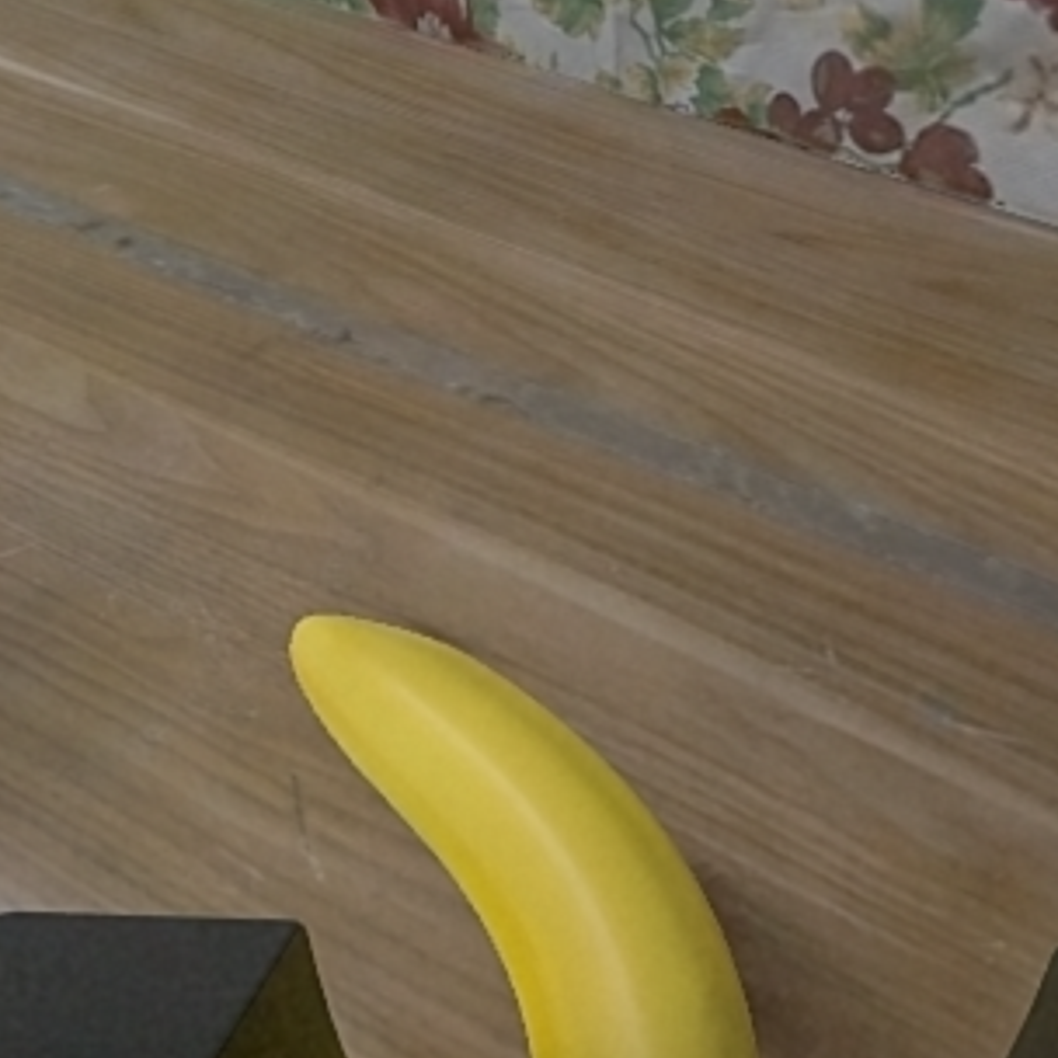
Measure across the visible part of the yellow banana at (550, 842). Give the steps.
Real size ≈ 3.5 cm
Edges: (464, 894), (633, 792)
Size in pixels = √((633 − 464)² + (894 − 792)²) = 197 px
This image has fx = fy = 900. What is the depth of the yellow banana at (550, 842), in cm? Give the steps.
Distance from the camera = focal length × real size / size in pixels = 900 × 3.5 / 197 = 16.0 cm
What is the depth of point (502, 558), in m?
0.342
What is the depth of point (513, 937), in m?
0.152
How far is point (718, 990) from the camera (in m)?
0.146
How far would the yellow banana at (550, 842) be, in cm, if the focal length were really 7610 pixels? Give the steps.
Distance from the camera = focal length × real size / size in pixels = 7610 × 3.5 / 197 = 135.2 cm
